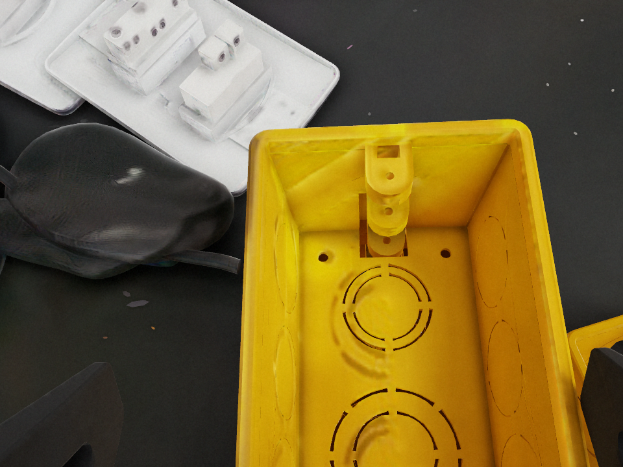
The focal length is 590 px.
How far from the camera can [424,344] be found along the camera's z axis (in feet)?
0.542

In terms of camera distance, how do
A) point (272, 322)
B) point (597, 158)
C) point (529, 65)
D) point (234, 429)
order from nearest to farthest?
point (272, 322)
point (234, 429)
point (597, 158)
point (529, 65)

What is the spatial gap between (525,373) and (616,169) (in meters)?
0.158

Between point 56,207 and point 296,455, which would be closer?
point 296,455

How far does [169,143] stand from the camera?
267 millimetres

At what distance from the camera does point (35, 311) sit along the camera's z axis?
24.6 cm

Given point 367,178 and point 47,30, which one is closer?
point 367,178

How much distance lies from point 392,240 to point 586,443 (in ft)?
0.333

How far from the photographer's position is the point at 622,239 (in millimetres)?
241

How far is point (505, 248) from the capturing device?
14.6cm

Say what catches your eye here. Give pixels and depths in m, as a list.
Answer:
- black mouse [147,207]: 0.225 m

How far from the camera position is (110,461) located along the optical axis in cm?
11.0

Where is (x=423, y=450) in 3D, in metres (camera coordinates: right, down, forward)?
(0.029, 0.057, 0.155)

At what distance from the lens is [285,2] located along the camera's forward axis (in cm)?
30.2

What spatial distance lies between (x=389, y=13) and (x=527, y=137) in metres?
0.180

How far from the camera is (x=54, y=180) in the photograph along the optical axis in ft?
0.773

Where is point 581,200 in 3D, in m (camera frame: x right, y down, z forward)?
(0.114, -0.014, 0.249)
